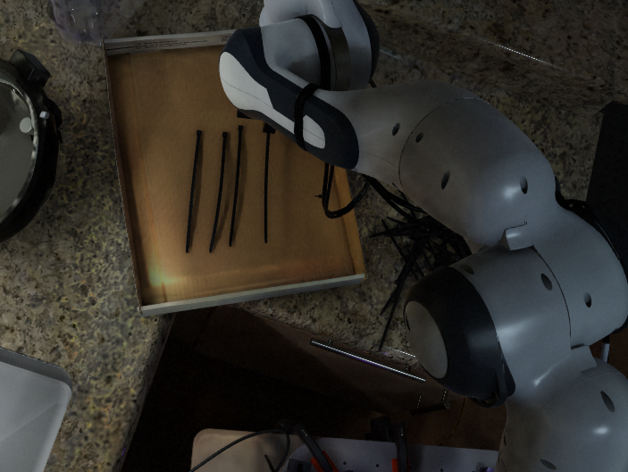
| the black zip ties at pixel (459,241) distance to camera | 128.8 cm |
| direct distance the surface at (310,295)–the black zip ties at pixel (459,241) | 24.1 cm |
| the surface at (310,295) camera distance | 124.3 cm |
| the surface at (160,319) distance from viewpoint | 118.9 cm |
